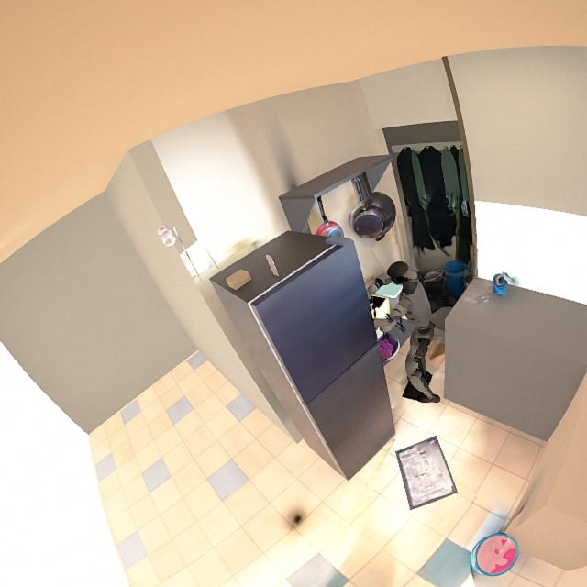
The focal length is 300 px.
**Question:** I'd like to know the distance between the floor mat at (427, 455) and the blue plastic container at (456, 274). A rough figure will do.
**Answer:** Around 2.0 meters.

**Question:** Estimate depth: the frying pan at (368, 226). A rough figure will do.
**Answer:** Approximately 2.0 meters.

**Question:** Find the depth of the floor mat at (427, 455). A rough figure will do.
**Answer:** I'd say 1.8 meters.

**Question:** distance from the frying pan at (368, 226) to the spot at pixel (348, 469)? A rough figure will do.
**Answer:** My estimate is 1.7 meters.

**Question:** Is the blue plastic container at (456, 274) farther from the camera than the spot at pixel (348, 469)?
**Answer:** yep

